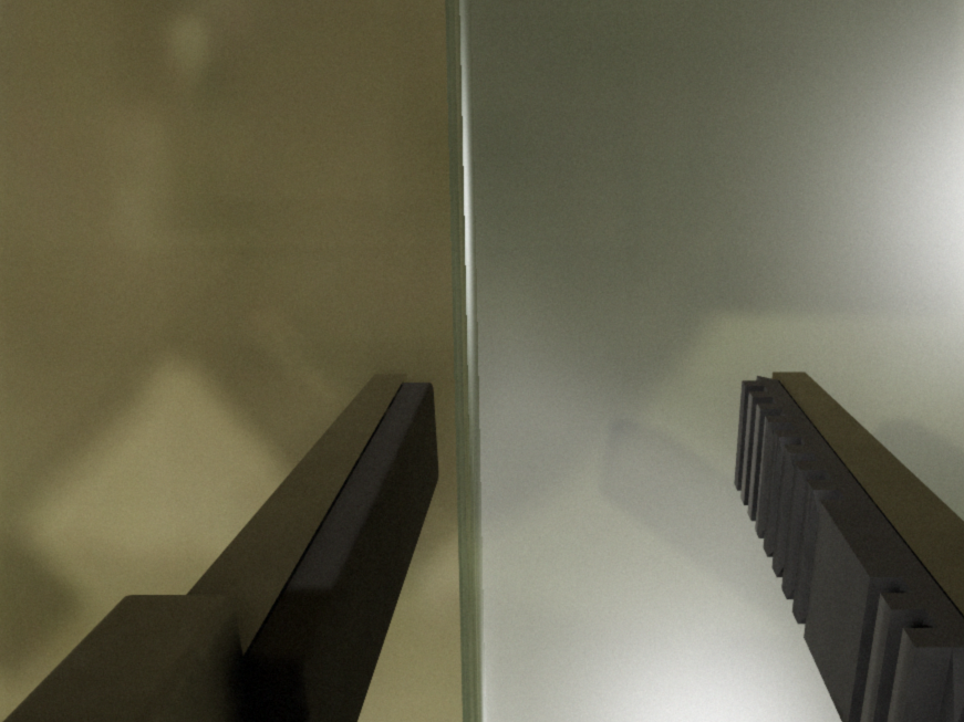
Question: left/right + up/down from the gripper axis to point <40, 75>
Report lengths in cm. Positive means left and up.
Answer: (8.2, 3.7)

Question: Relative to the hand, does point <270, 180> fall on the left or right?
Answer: left

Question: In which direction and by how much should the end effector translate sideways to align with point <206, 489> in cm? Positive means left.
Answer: 6.0

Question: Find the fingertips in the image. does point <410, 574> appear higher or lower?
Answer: lower

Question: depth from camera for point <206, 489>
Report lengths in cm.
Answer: 14.4

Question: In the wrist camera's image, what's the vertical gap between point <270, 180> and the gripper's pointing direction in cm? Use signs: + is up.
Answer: 2.3

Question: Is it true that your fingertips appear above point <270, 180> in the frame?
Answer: no

